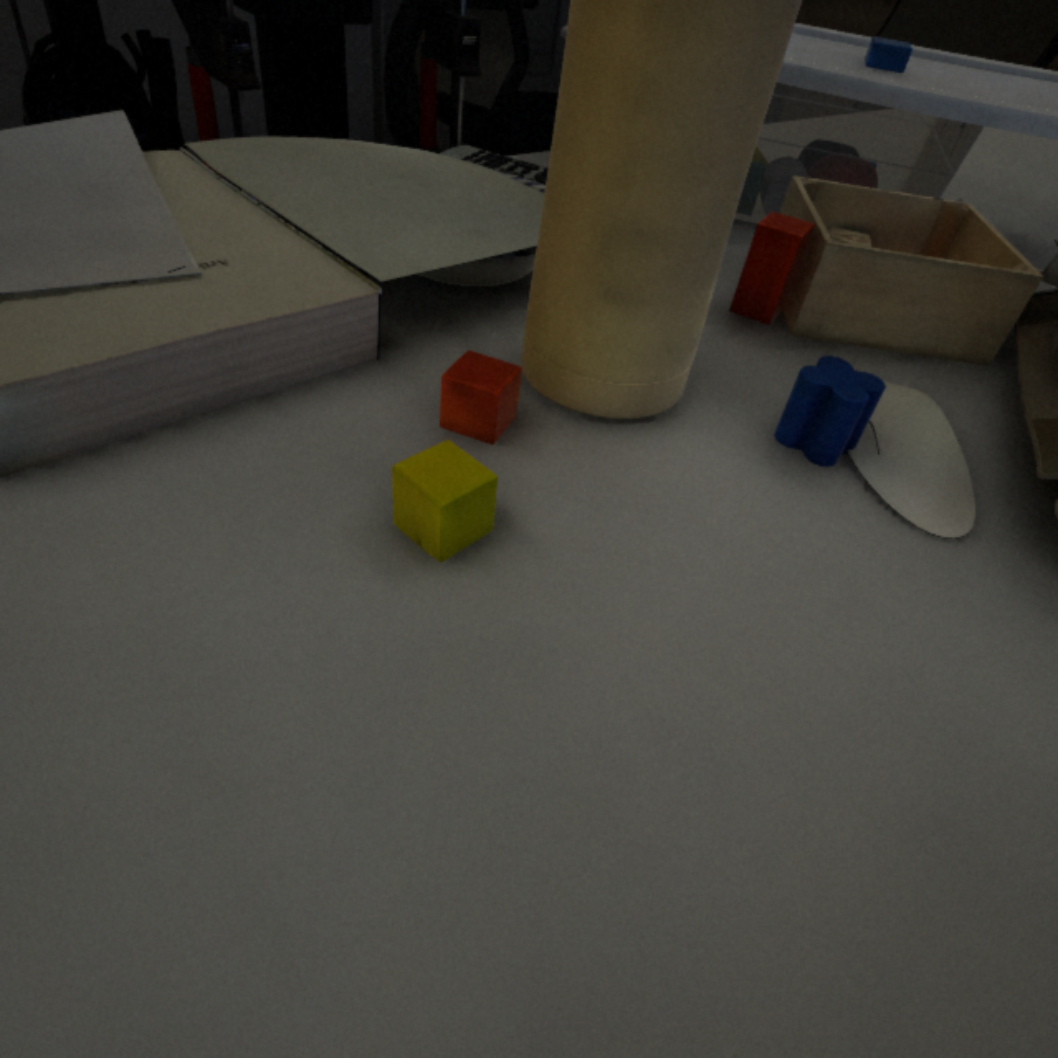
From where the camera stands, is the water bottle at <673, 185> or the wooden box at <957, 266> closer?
water bottle
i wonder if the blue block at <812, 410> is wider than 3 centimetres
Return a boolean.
True
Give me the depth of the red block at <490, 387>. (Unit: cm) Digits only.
34.1
